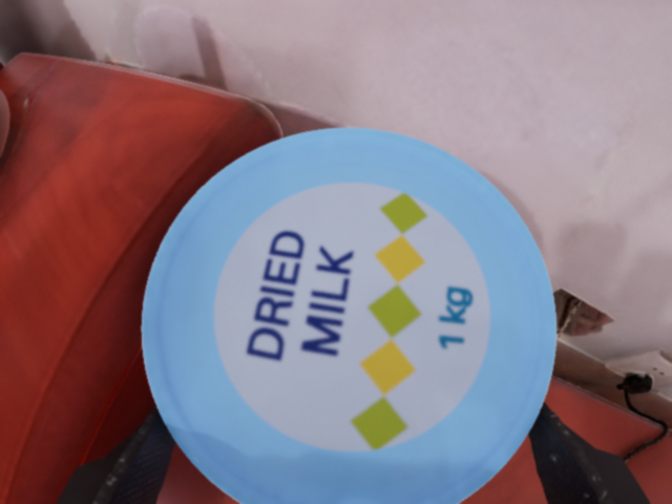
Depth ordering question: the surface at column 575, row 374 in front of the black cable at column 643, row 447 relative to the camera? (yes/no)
no
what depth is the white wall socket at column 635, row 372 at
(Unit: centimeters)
25.5 cm
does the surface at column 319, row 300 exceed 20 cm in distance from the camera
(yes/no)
no
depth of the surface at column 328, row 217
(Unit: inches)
3.6 in
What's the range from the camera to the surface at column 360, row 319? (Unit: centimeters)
8.0 cm
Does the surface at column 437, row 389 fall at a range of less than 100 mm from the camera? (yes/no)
yes
